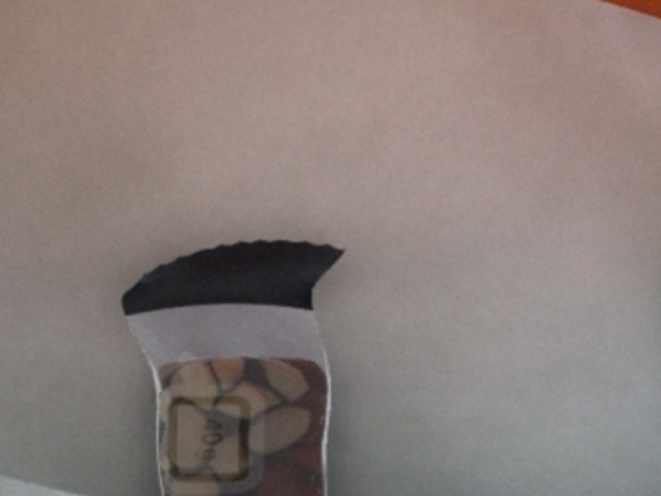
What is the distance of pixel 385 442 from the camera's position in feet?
0.504

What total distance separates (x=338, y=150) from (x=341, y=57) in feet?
0.112

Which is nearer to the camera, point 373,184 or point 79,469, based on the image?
point 79,469

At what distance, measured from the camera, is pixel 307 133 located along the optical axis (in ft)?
0.575

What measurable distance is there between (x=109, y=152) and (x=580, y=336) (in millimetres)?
152

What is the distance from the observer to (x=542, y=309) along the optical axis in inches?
6.79

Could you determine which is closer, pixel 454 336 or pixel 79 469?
pixel 79 469

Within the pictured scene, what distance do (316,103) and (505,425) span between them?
11.1 centimetres

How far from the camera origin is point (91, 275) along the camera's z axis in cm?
15.2

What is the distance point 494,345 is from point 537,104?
0.084m

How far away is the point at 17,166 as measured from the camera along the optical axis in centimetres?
15.6

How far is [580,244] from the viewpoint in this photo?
181mm

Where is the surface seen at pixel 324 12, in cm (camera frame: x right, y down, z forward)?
(0.0, -7.9, 19.0)

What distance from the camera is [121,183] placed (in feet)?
0.527

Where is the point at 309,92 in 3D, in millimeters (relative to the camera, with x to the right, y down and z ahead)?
(-6, -48, 180)

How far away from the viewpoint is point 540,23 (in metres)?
0.207

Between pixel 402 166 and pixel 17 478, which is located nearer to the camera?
pixel 17 478

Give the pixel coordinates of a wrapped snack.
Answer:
[224, 488]
